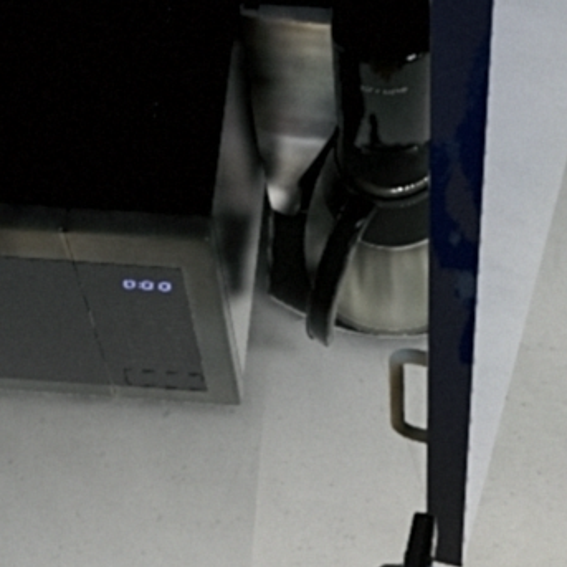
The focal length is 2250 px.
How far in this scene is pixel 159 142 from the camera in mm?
1603

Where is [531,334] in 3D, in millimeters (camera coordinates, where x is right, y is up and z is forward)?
(208, -43, 1883)

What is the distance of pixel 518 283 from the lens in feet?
3.71

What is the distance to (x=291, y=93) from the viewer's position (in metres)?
1.69

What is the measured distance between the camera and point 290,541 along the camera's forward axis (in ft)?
5.96

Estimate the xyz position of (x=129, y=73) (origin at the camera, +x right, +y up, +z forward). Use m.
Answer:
(-0.111, 0.151, 1.629)

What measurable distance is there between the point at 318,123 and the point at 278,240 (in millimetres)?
212

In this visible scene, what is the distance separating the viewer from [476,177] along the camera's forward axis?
31.82 inches

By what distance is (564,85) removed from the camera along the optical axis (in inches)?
44.69

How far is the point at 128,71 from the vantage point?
1.63m

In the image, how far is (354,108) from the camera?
5.402ft

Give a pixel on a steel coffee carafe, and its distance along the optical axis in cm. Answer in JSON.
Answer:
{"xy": [376, 237], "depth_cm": 175.6}

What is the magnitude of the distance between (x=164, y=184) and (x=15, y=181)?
106 millimetres
